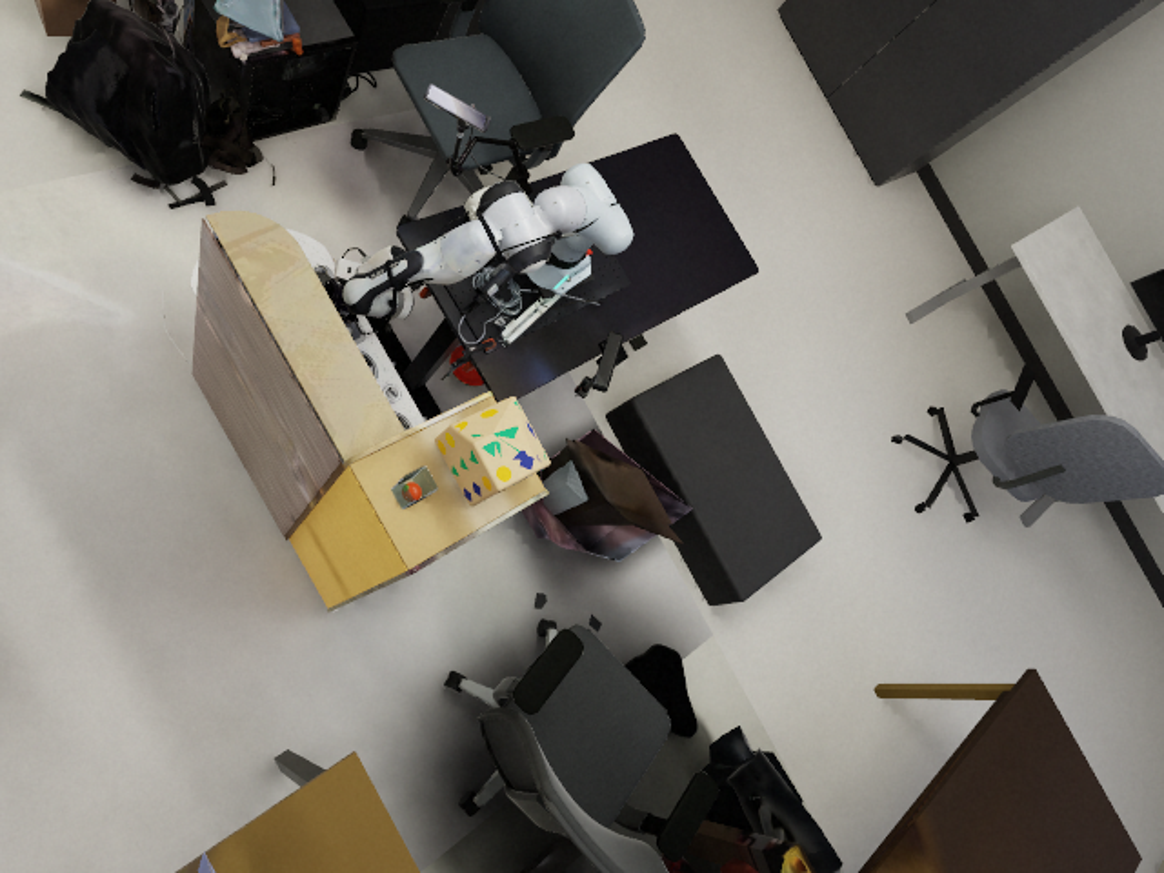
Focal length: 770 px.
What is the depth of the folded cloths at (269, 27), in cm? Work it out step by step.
True span ≈ 24.4 cm
Endpoints: (216, 31), (298, 25)
Apparent span = √((298 − 216)² + (31 − 25)²) = 82 px
Distance from the camera = focal length × true span / apparent span = 770 × 24.4 / 82 = 229.1 cm
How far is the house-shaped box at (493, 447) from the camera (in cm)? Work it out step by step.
True span ≈ 20.8 cm
Endpoints: (451, 471), (532, 427)
Apparent span = √((532 − 451)² + (471 − 427)²) = 92 px
Distance from the camera = focal length × true span / apparent span = 770 × 20.8 / 92 = 174.1 cm
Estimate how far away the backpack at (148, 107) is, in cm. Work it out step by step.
True span ≈ 40.5 cm
Endpoints: (116, 150), (190, 52)
Apparent span = √((190 − 116)² + (150 − 52)²) = 123 px
Distance from the camera = focal length × true span / apparent span = 770 × 40.5 / 123 = 253.5 cm
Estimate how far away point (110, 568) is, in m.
2.249
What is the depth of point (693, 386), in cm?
315.2
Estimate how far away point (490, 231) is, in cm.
173.3
